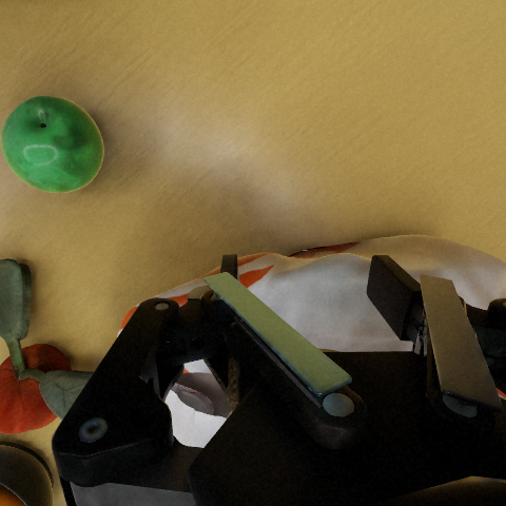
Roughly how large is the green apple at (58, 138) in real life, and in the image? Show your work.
Physical span ≈ 8.1 cm
Edge pixels: (19, 179), (86, 111)
Apparent span = √((86 - 19)² + (179 - 111)²) = 95 px
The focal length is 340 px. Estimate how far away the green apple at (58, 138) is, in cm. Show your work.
Depth = focal length · physical span / apparent span = 340 · 8.1 / 95 = 29.0 cm
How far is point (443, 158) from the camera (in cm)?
35.4
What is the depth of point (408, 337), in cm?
13.2
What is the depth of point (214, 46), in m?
0.335
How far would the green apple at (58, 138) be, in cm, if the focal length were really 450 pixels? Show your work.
Depth = focal length · physical span / apparent span = 450 · 8.1 / 95 = 38.4 cm
